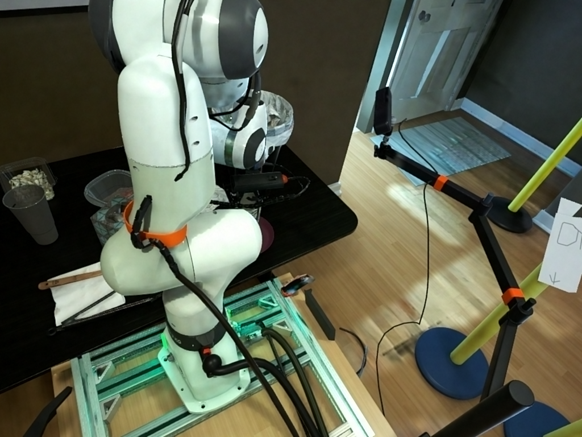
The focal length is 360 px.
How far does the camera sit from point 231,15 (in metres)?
0.411

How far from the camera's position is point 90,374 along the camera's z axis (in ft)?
2.518

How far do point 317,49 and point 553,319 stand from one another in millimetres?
1904

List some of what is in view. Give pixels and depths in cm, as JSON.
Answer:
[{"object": "wooden spoon", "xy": [87, 275], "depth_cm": 102.3}, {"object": "clear plastic container", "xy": [32, 164], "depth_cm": 125.5}, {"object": "post", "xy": [461, 367], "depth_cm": 169.8}, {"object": "tall grey cup", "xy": [33, 200], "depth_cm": 104.8}]

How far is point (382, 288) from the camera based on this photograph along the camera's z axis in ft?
6.603

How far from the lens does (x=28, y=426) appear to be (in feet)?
4.531

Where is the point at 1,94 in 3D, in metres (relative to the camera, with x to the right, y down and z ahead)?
(-0.901, -0.386, 1.130)

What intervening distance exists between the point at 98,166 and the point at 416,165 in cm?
113.5

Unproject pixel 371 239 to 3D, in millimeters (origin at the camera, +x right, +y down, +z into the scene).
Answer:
(501, 133, 2262)

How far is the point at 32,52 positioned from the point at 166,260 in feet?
3.346

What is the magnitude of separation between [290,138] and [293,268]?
719 mm

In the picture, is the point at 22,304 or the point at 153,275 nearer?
the point at 153,275

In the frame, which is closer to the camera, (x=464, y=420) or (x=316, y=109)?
(x=464, y=420)

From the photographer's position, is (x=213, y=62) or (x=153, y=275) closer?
(x=213, y=62)

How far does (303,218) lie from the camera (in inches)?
50.82

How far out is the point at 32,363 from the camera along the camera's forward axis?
854mm

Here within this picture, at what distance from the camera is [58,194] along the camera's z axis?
1.239 meters

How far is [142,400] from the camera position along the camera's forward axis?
2.551 ft
